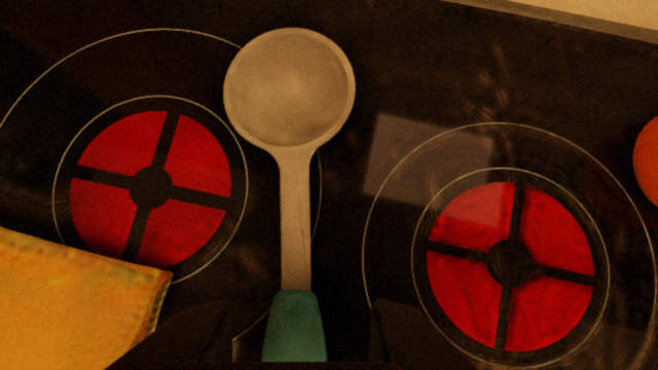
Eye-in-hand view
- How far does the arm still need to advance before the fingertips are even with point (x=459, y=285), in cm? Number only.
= 2.3
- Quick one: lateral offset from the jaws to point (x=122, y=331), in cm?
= left by 4.9
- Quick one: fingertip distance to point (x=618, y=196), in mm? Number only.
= 107
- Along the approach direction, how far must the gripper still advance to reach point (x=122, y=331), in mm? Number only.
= 8
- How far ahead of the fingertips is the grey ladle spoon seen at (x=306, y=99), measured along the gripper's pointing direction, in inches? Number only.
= 1.5
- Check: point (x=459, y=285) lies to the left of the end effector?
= no
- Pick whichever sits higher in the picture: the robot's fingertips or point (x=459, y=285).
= point (x=459, y=285)
